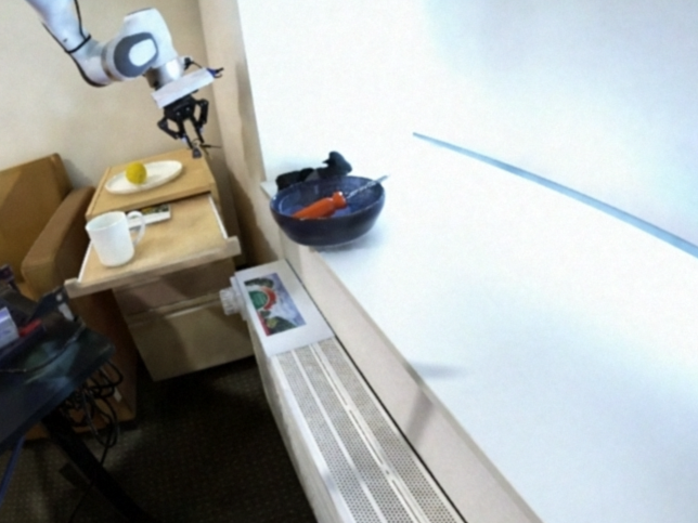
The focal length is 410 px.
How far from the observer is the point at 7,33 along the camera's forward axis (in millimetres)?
989

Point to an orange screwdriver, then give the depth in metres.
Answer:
[330, 210], 0.635 metres

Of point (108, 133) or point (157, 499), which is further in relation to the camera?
point (108, 133)

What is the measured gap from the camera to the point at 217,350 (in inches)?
52.26

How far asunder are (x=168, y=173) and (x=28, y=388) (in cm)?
92.0

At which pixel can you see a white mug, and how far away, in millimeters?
(104, 240), 728 millimeters

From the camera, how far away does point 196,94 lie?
4.795ft

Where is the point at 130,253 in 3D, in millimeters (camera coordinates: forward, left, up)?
(788, 465, 8)

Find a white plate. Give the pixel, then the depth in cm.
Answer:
(159, 173), 120.3 cm

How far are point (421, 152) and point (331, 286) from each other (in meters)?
0.531

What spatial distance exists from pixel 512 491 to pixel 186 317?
1144 millimetres

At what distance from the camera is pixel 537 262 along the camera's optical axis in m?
0.536

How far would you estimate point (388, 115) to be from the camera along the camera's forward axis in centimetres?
97.7

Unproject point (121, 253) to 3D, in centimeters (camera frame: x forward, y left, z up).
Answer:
(76.4, 47.2, 0.7)

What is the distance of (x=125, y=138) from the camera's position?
1410 mm

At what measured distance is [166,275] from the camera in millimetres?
1134

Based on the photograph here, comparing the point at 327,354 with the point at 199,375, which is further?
the point at 199,375

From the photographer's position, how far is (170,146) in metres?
1.510

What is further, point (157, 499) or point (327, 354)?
point (157, 499)

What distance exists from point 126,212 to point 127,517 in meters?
0.847
